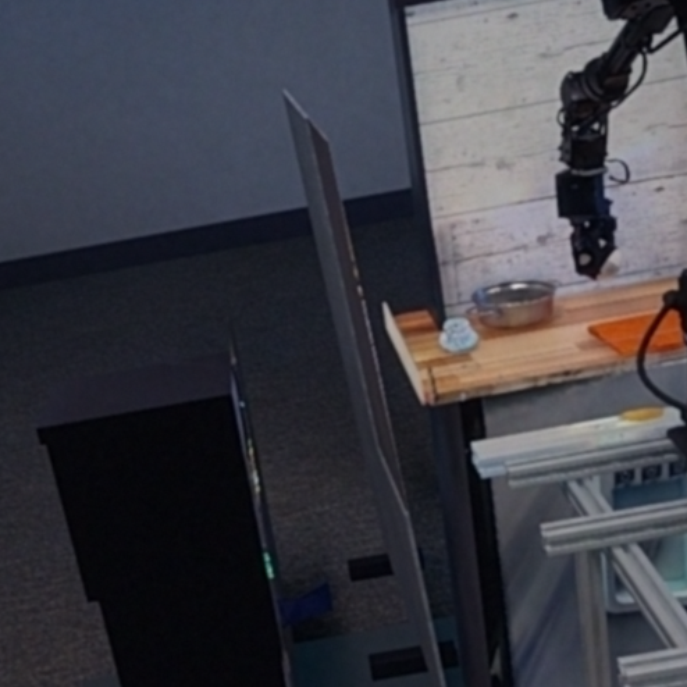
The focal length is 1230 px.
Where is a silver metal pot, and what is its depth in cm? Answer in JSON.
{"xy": [512, 308], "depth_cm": 135.3}
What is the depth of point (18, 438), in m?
2.92
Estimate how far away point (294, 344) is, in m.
3.23
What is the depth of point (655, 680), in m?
0.77
